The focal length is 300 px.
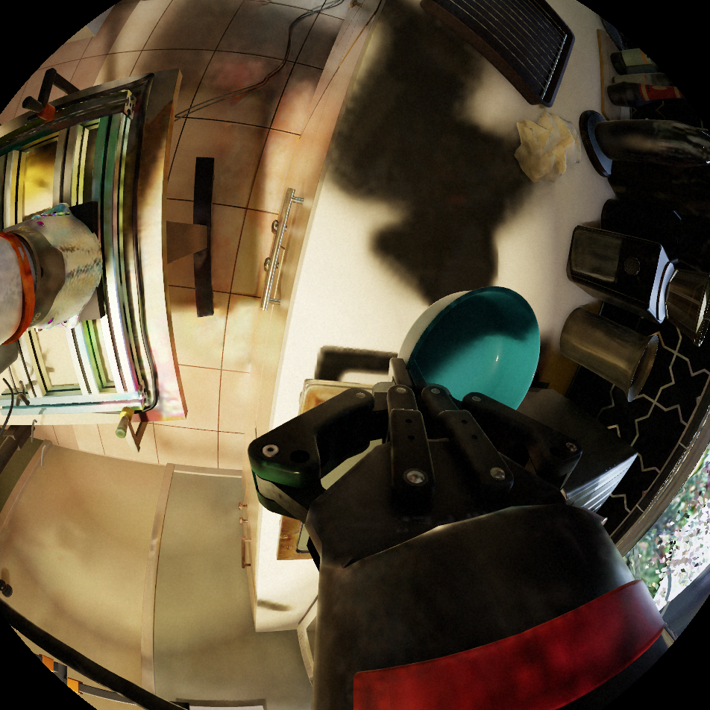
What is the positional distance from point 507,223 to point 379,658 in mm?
453

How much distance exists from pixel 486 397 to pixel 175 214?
1.254 metres

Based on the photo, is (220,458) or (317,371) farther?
(220,458)

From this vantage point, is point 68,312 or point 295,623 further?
point 295,623

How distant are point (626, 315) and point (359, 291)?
0.594 metres

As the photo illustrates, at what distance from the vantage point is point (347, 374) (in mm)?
371

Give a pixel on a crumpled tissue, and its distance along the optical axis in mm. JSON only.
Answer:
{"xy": [551, 154], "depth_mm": 301}

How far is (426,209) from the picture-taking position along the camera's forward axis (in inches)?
12.37

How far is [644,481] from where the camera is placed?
13.71 inches

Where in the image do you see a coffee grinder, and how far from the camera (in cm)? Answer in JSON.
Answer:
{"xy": [648, 277], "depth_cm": 27.1}

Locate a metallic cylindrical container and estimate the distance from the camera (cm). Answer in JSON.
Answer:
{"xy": [626, 349], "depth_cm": 34.7}

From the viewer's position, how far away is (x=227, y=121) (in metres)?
0.835

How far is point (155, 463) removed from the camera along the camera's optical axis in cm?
131.9

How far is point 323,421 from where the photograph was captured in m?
0.103

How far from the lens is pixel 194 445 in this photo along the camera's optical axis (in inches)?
53.32

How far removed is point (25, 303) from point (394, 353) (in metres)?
0.434

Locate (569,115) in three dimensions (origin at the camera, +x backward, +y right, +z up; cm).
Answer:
(-30.1, 38.3, 42.9)

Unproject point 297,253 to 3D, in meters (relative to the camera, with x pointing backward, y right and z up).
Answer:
(-0.355, -0.072, 0.130)

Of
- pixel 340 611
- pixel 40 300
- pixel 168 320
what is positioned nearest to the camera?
pixel 340 611

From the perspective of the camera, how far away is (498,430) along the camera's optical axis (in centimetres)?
12.1
